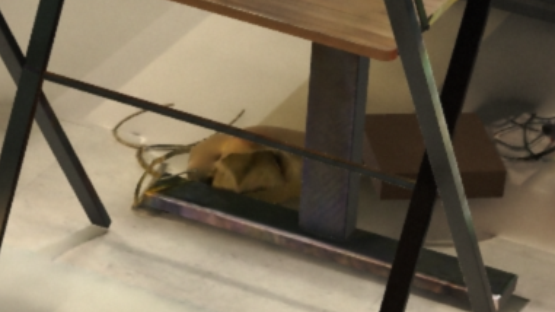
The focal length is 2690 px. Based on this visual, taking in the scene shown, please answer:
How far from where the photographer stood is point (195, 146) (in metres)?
4.324

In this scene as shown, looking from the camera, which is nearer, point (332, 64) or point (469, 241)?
point (469, 241)

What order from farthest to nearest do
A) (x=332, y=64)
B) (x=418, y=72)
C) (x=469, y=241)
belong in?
(x=332, y=64) > (x=469, y=241) > (x=418, y=72)

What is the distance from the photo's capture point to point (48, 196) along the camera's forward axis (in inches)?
167.51

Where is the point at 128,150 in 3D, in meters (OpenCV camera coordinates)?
(-0.243, -0.008, 4.403)

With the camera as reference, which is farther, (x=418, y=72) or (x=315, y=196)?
(x=315, y=196)

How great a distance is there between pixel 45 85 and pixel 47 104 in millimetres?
738

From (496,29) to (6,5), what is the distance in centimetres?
88.8

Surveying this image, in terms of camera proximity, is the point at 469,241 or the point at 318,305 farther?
the point at 318,305

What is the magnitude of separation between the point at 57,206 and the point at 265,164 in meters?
0.335

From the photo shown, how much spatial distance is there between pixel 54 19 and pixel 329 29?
61.8 cm

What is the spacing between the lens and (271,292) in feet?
13.301

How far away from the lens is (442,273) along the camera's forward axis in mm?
4059

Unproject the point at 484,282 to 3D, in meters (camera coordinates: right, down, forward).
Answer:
(0.288, 0.175, 3.740)

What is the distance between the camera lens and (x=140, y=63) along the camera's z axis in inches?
184.26

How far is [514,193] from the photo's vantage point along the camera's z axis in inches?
172.43

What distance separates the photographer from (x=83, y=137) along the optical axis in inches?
174.43

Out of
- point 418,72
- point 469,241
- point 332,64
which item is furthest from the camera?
point 332,64

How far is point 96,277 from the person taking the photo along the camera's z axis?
4.052 meters

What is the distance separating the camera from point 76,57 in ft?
15.357

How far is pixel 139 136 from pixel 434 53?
63.9 centimetres

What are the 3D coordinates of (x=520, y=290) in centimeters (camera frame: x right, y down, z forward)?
(37.2, 20.6, 411.4)

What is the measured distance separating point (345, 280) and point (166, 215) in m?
0.323
